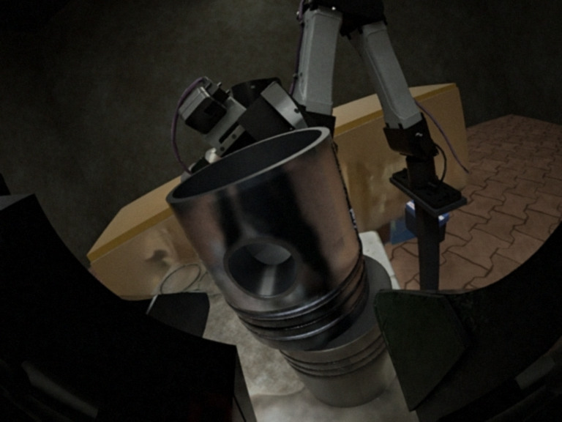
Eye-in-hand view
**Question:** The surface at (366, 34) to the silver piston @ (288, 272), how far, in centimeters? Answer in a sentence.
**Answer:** I'd say 39.8 cm.

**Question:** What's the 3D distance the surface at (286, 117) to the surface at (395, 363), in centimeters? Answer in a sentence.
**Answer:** It comes to 22.8 cm.

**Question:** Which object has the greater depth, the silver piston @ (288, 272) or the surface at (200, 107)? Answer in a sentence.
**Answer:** The surface at (200, 107) is further.

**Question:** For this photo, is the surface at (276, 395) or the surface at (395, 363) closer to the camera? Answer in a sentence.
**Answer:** The surface at (395, 363) is the nearer one.

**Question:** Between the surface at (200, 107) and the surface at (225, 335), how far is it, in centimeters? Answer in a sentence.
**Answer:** I get 31.0 cm.

